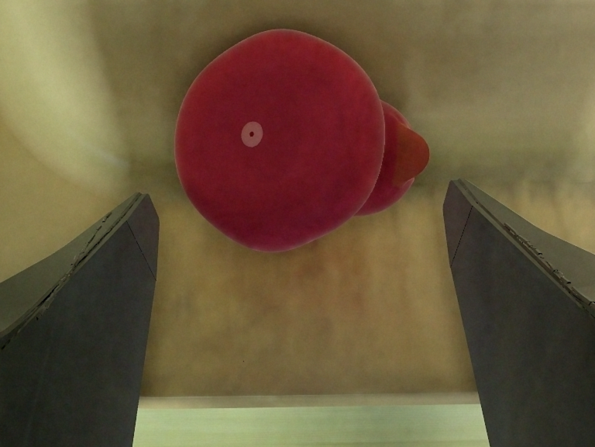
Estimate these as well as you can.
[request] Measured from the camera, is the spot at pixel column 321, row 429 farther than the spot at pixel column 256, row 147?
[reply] Yes
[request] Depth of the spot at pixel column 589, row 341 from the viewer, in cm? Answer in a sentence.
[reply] The spot at pixel column 589, row 341 lies at roughly 8.1 cm from the camera.
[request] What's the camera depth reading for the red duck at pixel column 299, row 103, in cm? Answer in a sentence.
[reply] From where the picture was taken, the red duck at pixel column 299, row 103 is about 13.1 cm away.
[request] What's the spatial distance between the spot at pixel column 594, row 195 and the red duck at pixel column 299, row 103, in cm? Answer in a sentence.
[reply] The direct distance between the spot at pixel column 594, row 195 and the red duck at pixel column 299, row 103 works out to 9.1 cm.
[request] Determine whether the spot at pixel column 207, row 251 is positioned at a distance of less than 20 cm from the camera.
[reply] Yes
